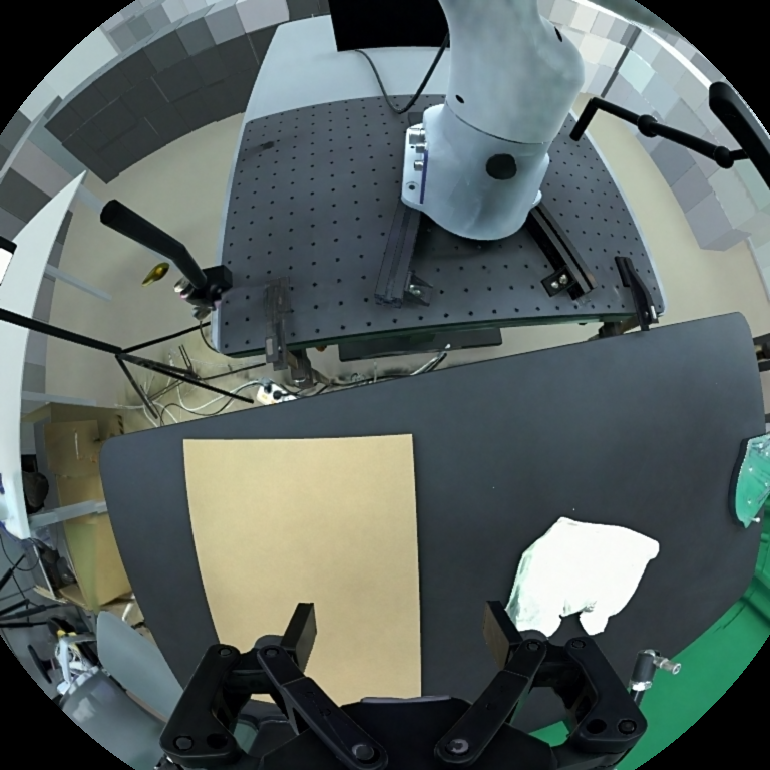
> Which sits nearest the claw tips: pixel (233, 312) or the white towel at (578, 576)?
white towel
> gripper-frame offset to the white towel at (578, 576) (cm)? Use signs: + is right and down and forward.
[24, 11, 16]
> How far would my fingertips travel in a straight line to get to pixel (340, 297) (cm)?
32
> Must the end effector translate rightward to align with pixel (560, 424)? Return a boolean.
true
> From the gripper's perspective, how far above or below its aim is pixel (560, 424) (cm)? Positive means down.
-8
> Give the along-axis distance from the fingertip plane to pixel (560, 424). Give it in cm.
20
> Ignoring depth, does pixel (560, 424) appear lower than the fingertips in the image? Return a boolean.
false
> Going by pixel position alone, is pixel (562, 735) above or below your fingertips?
below
